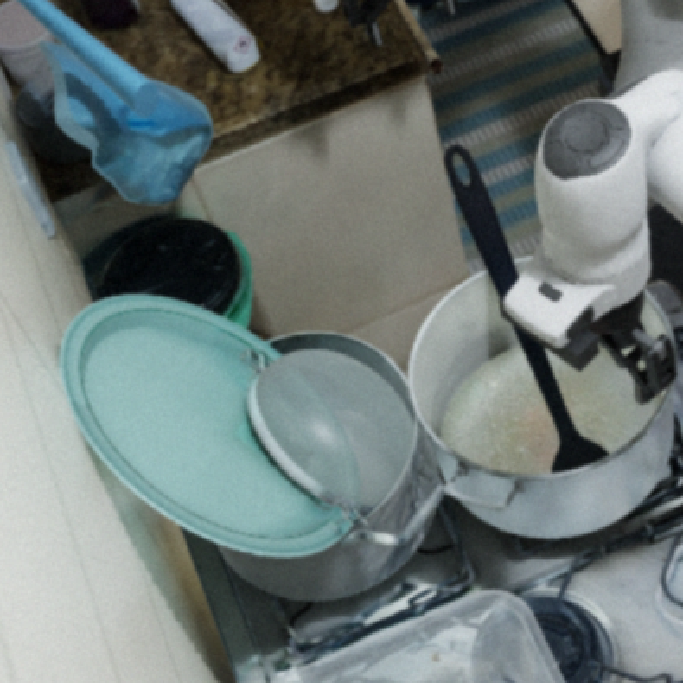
**Question:** Straight-line distance, the round teal plastic tray @ (x=128, y=403) to the mesh strainer @ (x=344, y=455), in m? No need to be exact. Just the number.
**Answer:** 0.2

**Question:** What depth would a depth sensor at the camera report for the round teal plastic tray @ (x=128, y=403), in m? No need to be exact. Just the number.
**Answer:** 1.6

**Question:** Please report the distance between the lens and the blue plastic bag @ (x=120, y=118). Give it in m. No need to be exact. Just the number.
**Answer:** 1.9

**Question:** What's the distance to the mesh strainer @ (x=344, y=455) from the camera position, in m? No need to be exact. Just the number.
**Answer:** 1.7

